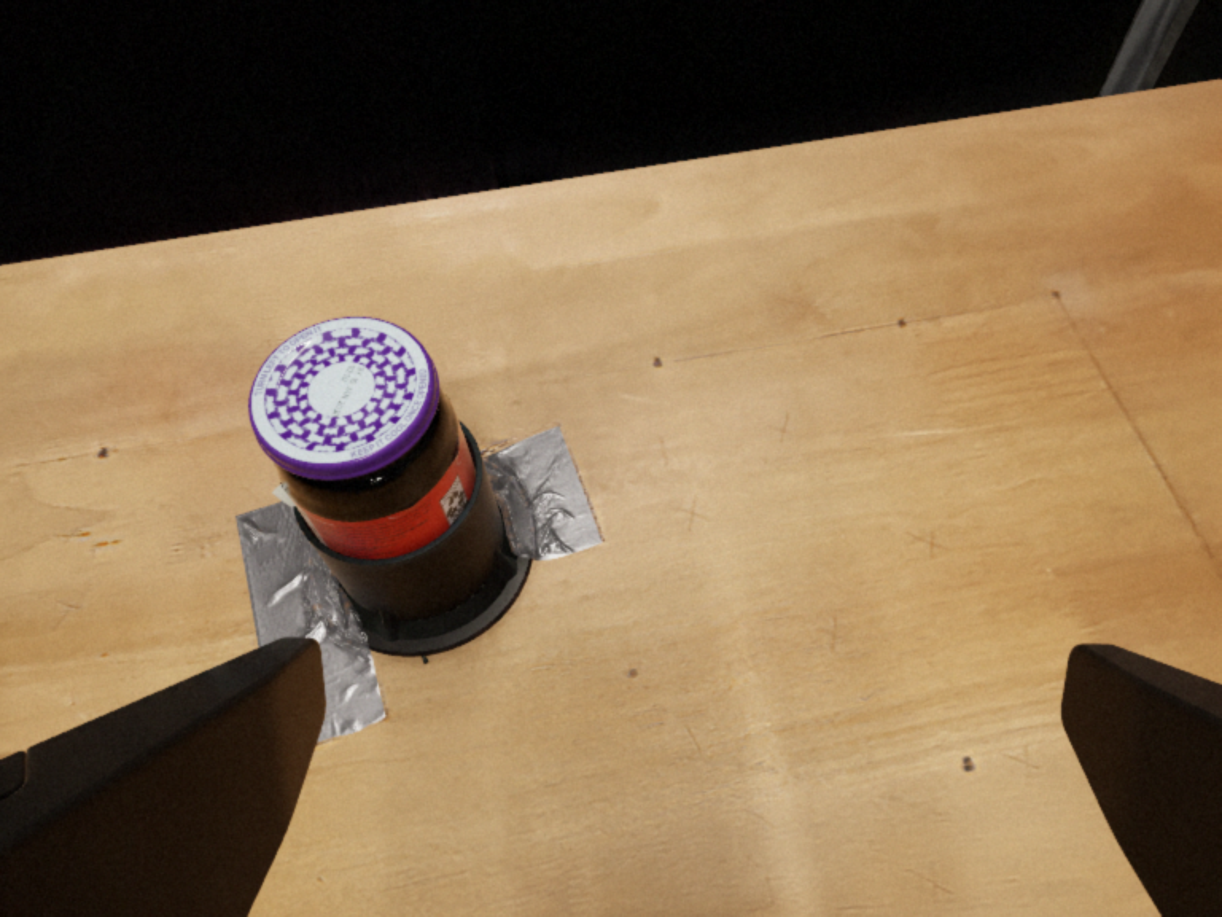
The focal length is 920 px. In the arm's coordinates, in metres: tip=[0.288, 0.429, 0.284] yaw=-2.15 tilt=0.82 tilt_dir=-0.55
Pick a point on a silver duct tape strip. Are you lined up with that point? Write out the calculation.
Silver duct tape strip: at (535, 527)
Spot straight below the gripper: (665, 910)
Error right in the picture ≈ -0.060 m
Error up in the picture ≈ 0.165 m
Picture right, in the arm's axes = (cos(yaw), sin(yaw)) = (cos(-2.15), sin(-2.15)) = (-0.547, -0.837)
Picture up, in the arm's axes = (-sin(yaw), cos(yaw)) = (0.837, -0.547)
Move = error right × picture right + error up × picture up = -0.060 × (-0.547, -0.837) + 0.165 × (0.837, -0.547) = (0.171, -0.040) m
Target = tip + move = (0.288, 0.429) + (0.171, -0.040) = (0.459, 0.389) m
Length of the move = √(0.171² + (-0.040)²) = 0.176 m
Lined up (within 0.02 m)? 0.176 ≥ 0.02, so no
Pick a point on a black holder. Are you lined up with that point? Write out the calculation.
Black holder: at (400, 612)
Spot straight below the gripper: (665, 910)
Error right in the picture ≈ -0.115 m
Error up in the picture ≈ 0.115 m
Picture right, in the arm's axes = (cos(yaw), sin(yaw)) = (cos(-2.15), sin(-2.15)) = (-0.547, -0.837)
Picture up, in the arm's axes = (-sin(yaw), cos(yaw)) = (0.837, -0.547)
Move = error right × picture right + error up × picture up = -0.115 × (-0.547, -0.837) + 0.115 × (0.837, -0.547) = (0.159, 0.033) m
Target = tip + move = (0.288, 0.429) + (0.159, 0.033) = (0.447, 0.462) m
Length of the move = √(0.159² + 0.033²) = 0.162 m
Lined up (within 0.02 m)? 0.162 ≥ 0.02, so no
